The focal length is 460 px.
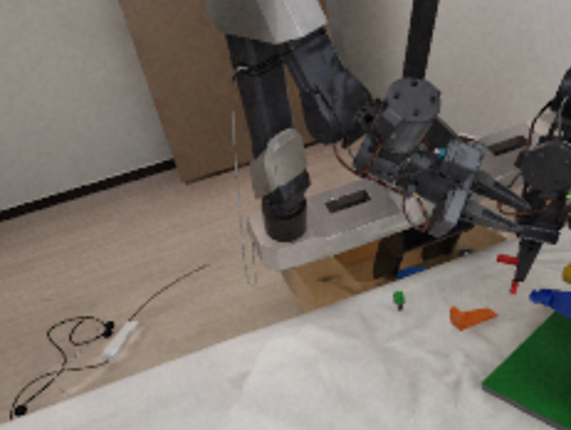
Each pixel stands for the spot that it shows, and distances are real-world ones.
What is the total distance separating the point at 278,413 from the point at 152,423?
20.3 cm

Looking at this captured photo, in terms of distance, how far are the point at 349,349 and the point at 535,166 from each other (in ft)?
1.257

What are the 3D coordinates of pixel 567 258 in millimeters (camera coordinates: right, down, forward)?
(514, 83, 854)

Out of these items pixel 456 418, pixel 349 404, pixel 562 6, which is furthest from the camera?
pixel 562 6

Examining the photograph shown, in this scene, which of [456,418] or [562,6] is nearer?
[456,418]

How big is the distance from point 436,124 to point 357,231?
0.280 metres

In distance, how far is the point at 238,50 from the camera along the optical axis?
0.635m

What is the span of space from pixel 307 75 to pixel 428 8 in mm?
412

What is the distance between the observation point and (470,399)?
0.608 m

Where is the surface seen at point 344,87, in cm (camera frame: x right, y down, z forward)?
(7.0, -14.7, 56.3)

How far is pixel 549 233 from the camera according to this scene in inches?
24.29

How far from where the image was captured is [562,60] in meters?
1.848

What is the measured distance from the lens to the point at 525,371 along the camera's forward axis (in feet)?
2.021

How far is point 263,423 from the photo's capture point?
2.078ft

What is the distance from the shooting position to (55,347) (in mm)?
1686

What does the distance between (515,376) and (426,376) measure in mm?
115

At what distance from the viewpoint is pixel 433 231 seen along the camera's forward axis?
1.794 feet

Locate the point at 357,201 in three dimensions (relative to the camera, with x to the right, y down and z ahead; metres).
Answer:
(0.149, -0.024, 0.975)

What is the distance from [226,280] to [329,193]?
3.323 feet

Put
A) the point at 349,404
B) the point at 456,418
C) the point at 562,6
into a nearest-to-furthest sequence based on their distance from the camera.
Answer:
the point at 456,418
the point at 349,404
the point at 562,6

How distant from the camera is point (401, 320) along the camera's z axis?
0.792 metres
